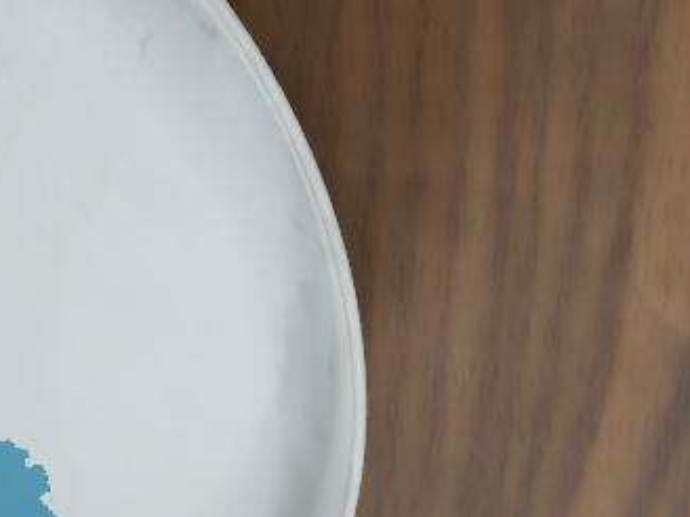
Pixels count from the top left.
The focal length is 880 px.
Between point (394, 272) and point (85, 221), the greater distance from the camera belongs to point (394, 272).
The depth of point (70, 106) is 14 cm.
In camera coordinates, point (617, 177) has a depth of 17 cm.
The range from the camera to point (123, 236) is 15 cm.
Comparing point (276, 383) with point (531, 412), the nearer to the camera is point (276, 383).
